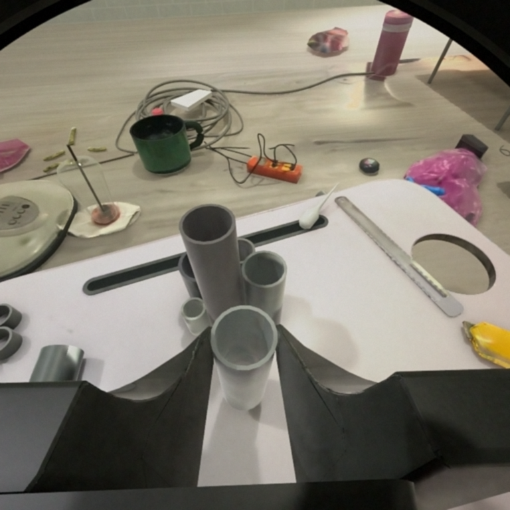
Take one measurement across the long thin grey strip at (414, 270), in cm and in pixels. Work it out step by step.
True size: about 19.0 cm
Edges: (340, 195), (458, 314)
Size in the image = sqrt((458 - 340)^2 + (314 - 195)^2) = 168 px
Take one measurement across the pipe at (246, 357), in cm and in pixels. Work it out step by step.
True size: about 2.8 cm
Edges: (214, 357), (273, 357)
Size in the image = 273 - 214 = 59 px
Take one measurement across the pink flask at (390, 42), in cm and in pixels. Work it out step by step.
True size: about 11.0 cm
Edges: (379, 39), (403, 47)
Size in the image = sqrt((403 - 379)^2 + (47 - 39)^2) = 25 px
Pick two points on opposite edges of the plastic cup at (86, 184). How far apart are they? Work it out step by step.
True size: about 8.9 cm
Edges: (73, 197), (102, 170)
Size in the image = sqrt((102 - 73)^2 + (197 - 170)^2) = 40 px
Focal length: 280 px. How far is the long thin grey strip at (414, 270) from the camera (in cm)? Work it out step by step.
Depth = focal length * true size / size in the image = 280 * 19.0 / 168 = 31.7 cm
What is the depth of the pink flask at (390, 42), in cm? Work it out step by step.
Depth = focal length * true size / size in the image = 280 * 11.0 / 25 = 123.2 cm
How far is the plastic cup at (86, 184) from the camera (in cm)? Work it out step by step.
Depth = focal length * true size / size in the image = 280 * 8.9 / 40 = 62.3 cm
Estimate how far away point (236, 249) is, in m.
0.172
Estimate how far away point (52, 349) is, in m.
0.222
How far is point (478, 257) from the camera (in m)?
0.322
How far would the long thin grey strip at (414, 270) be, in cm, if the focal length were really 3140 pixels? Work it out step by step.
Depth = focal length * true size / size in the image = 3140 * 19.0 / 168 = 355.1 cm
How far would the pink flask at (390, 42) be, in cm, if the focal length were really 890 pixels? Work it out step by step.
Depth = focal length * true size / size in the image = 890 * 11.0 / 25 = 391.6 cm
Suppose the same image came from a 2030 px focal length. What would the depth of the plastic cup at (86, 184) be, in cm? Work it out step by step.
Depth = focal length * true size / size in the image = 2030 * 8.9 / 40 = 451.7 cm
